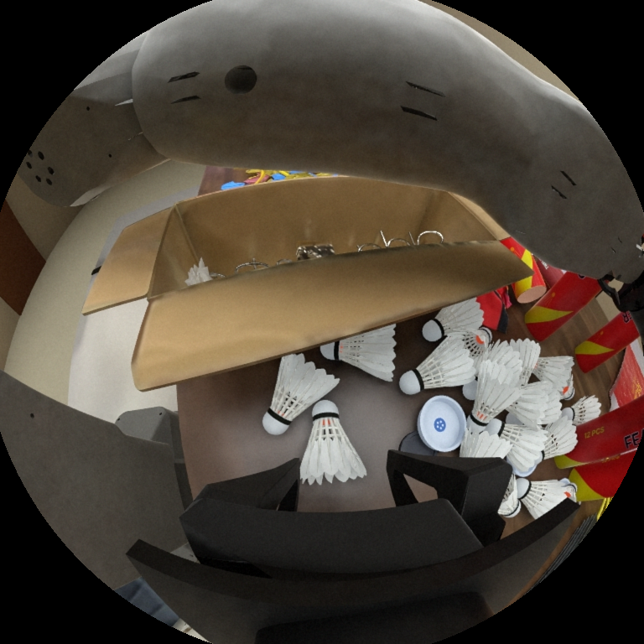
Question: Need the farther of the white tube cap at (440, 413) and the point at (247, 464) from the camera.
Answer: the white tube cap at (440, 413)

Question: Give an estimate of the distance between the white tube cap at (440, 413) and the shuttlecock at (500, 380).
Answer: around 76 millimeters

Question: Could you check if the shuttlecock at (500, 380) is closer to the camera than 130 millimeters?
Answer: no

Question: For this image, determine the depth of the point at (467, 231).
Answer: around 236 millimeters

Question: From the camera's point of view, is the point at (407, 160) more than 30 millimeters away?
Answer: yes

Question: Who's farther from the camera here, the point at (527, 392) or the point at (68, 350)?
Answer: the point at (68, 350)

Question: How much distance separates the camera from the point at (105, 332)?
Answer: around 1040 millimeters

